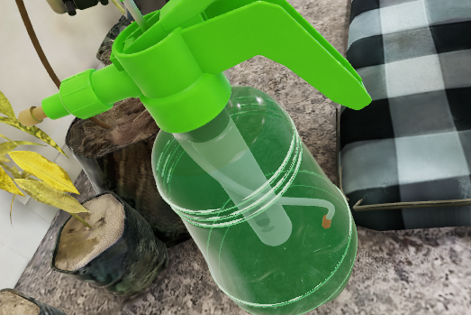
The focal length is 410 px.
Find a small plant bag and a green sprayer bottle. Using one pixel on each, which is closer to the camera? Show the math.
Small plant bag: at (121, 263), depth: about 33.7 cm
Green sprayer bottle: at (254, 237), depth: about 22.8 cm
Comparison: 22.8 < 33.7
Closer: green sprayer bottle
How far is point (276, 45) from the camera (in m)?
0.186
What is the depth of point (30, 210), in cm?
46.1
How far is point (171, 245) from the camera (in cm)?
40.1
